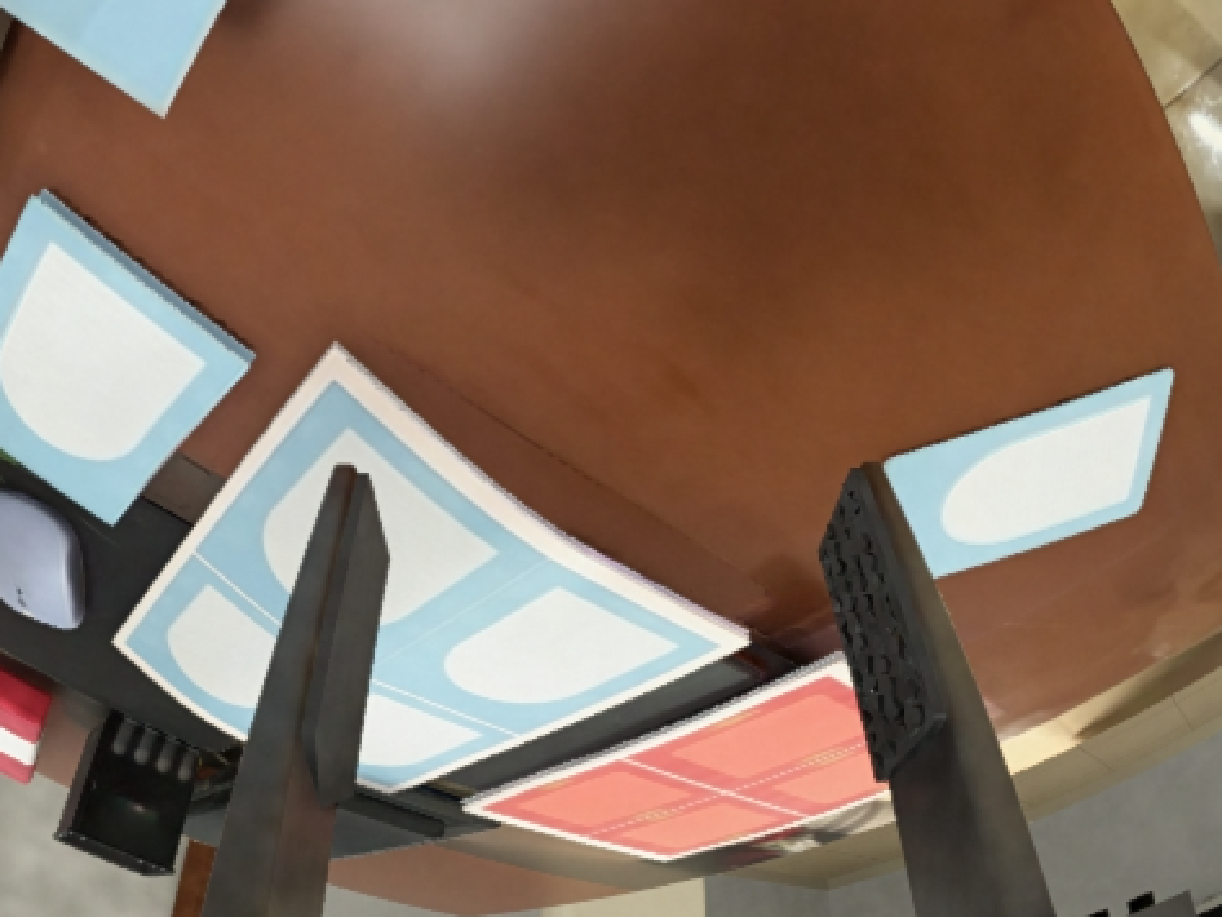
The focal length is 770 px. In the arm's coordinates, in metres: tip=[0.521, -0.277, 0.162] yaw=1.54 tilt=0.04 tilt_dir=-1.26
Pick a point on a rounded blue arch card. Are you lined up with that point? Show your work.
Rounded blue arch card: at (954, 525)
Spot straight below the gripper: (602, 215)
Gap right in the image ≈ 0.163 m
Gap up in the image ≈ -0.139 m
Image right, in the arm's axes = (cos(yaw), sin(yaw)) = (cos(1.54), sin(1.54)) = (0.031, 1.000)
Image up, in the arm's axes = (-sin(yaw), cos(yaw)) = (-1.000, 0.031)
Move = gap right × image right + gap up × image up = 0.163 × (0.031, 1.000) + (-0.139) × (-1.000, 0.031) = (0.144, 0.159) m
New position = tip + move = (0.521, -0.277) + (0.144, 0.159) = (0.665, -0.118) m
Length of the move = √(0.144² + 0.159²) = 0.215 m
Lined up (within 0.02 m)? 0.215 ≥ 0.02, so no
